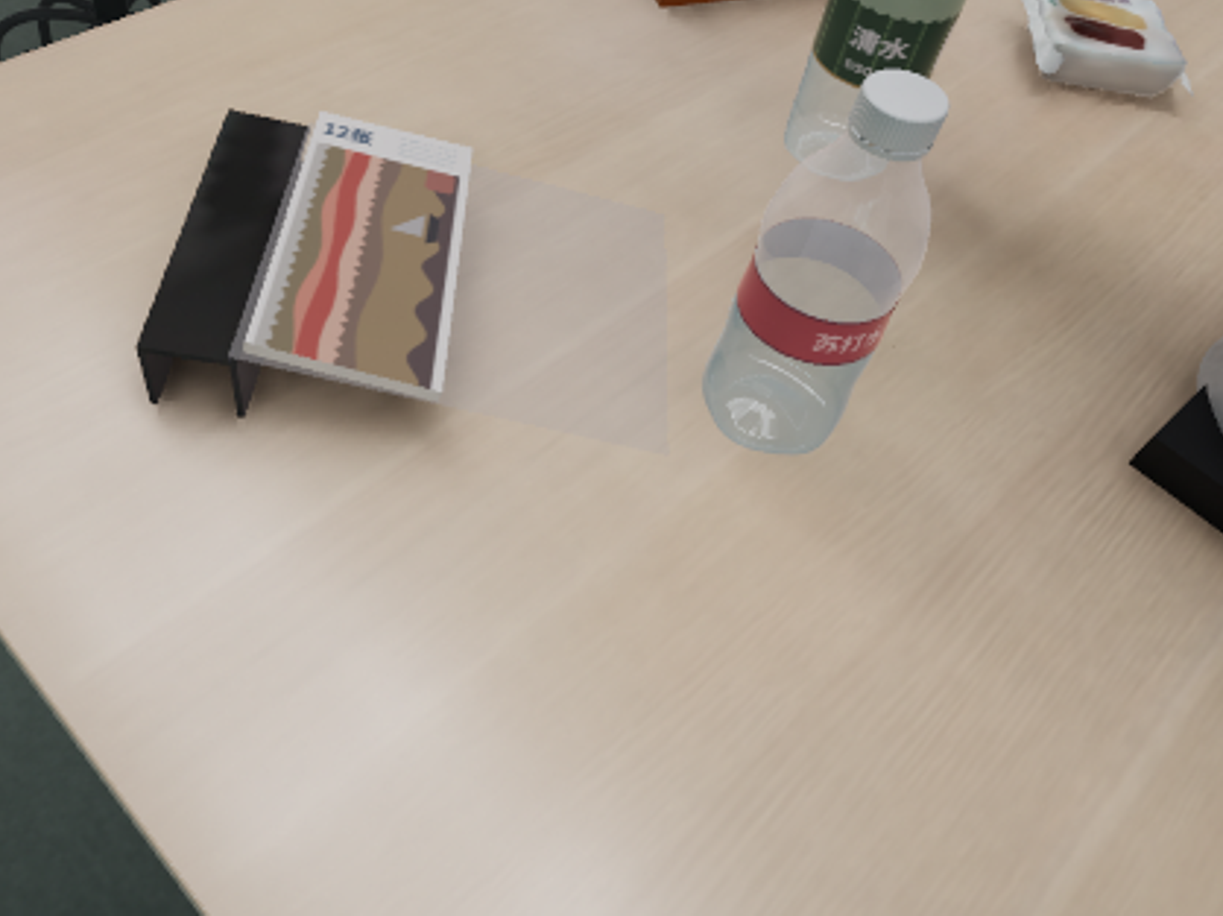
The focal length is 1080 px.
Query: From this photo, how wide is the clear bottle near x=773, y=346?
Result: ~2.3 inches
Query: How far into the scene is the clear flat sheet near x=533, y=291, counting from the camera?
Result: ~20.1 inches
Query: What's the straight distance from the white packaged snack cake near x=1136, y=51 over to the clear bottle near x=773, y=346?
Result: ~16.5 inches
